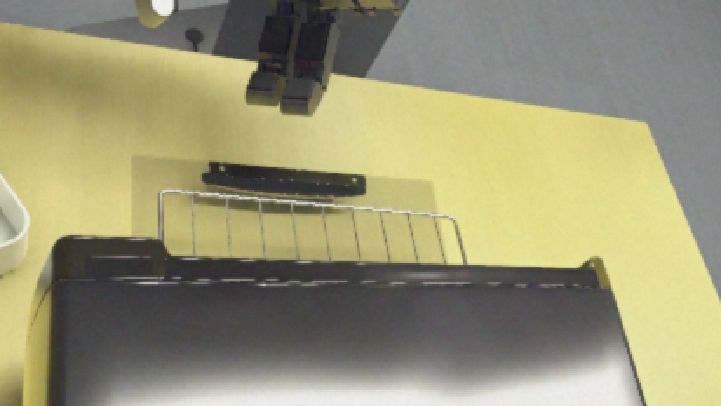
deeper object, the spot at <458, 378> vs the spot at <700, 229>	the spot at <700, 229>
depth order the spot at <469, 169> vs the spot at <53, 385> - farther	the spot at <469, 169>
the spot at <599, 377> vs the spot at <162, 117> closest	the spot at <599, 377>
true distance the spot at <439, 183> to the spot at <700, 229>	165 cm
